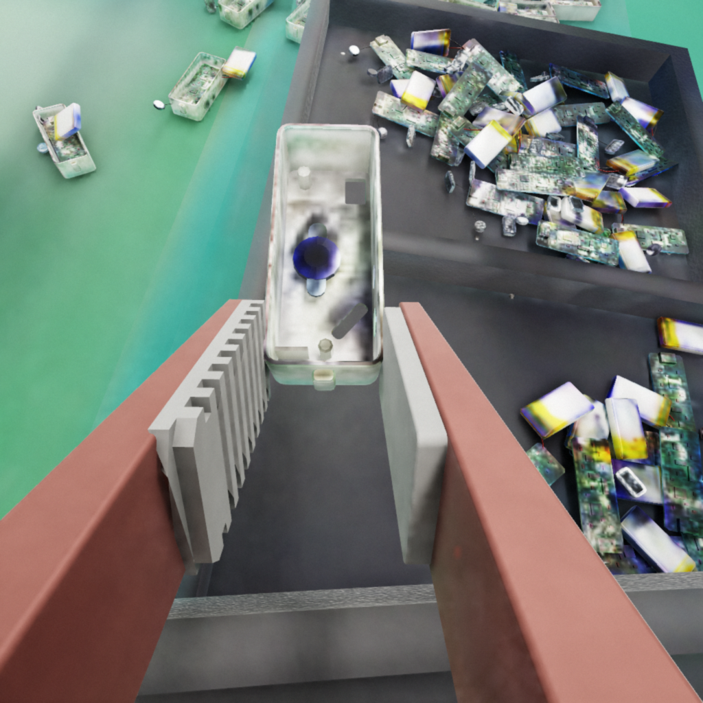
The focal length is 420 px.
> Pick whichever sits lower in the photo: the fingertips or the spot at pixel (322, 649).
The spot at pixel (322, 649).
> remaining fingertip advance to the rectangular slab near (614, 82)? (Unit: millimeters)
304 millimeters.
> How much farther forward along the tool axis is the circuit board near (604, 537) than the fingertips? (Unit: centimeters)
7 centimeters.
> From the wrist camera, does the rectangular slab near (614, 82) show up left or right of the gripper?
Right.
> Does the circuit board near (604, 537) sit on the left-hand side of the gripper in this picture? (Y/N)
N.
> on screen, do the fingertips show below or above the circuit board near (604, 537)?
Above.
